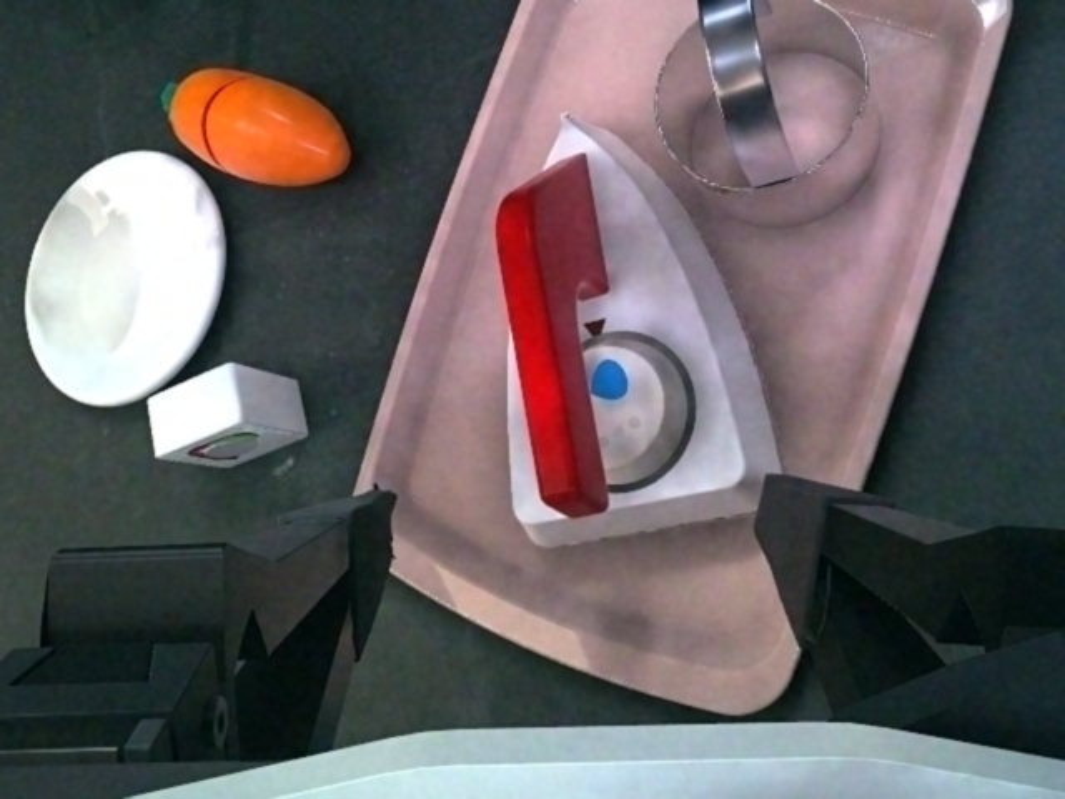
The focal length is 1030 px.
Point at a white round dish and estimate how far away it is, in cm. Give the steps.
Pixel: (155, 293)
Endpoints: (67, 396), (184, 161)
Size in the image = sqrt((184 - 67)^2 + (396 - 161)^2) = 263 px
True size ≈ 10.0 cm
Depth = focal length * true size / size in the image = 1030 * 10.0 / 263 = 39.2 cm
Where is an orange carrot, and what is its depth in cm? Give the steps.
Pixel: (195, 100)
Endpoints: (190, 149), (214, 68)
Size in the image = sqrt((214 - 190)^2 + (149 - 68)^2) = 84 px
True size ≈ 2.9 cm
Depth = focal length * true size / size in the image = 1030 * 2.9 / 84 = 35.6 cm
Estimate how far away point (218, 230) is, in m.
0.376
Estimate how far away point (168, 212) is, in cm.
39.7
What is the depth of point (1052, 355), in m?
0.264
